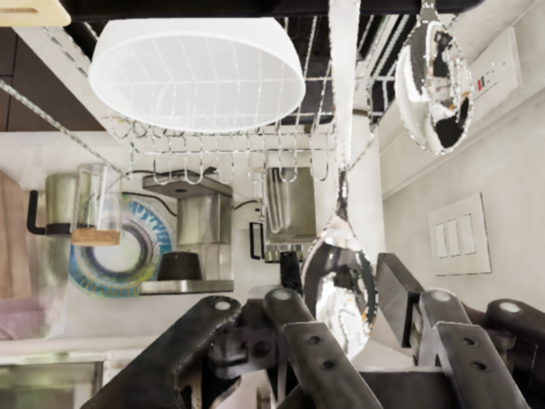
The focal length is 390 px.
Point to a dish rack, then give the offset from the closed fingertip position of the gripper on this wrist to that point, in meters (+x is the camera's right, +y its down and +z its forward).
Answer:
(312, 53), offset (0.018, -0.202, 0.278)

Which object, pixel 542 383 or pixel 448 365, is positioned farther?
pixel 542 383

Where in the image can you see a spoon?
(335, 253)

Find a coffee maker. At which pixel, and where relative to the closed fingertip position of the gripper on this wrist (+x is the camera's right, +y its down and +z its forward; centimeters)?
(209, 244), offset (-21.9, 9.3, 102.4)

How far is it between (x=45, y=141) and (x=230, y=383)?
942 millimetres

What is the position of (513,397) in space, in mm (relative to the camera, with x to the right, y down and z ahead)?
(47, 37, 76)

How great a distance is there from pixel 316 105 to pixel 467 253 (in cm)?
34.6

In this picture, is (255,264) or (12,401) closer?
(12,401)

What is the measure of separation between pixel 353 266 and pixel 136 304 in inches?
55.49

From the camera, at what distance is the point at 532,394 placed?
0.114 m

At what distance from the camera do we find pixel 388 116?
77.0cm

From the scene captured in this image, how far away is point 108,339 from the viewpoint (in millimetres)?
1335

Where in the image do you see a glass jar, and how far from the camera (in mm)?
[105, 213], 971 mm

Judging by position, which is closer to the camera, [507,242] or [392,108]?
[507,242]

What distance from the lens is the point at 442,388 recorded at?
0.286ft

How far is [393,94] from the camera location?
1.157 feet

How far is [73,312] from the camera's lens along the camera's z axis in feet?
4.638

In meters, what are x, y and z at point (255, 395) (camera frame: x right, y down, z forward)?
(-0.043, 0.495, 1.019)

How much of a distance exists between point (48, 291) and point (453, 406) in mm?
1333

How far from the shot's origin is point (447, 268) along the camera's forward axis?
0.713 metres

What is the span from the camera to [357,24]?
157mm
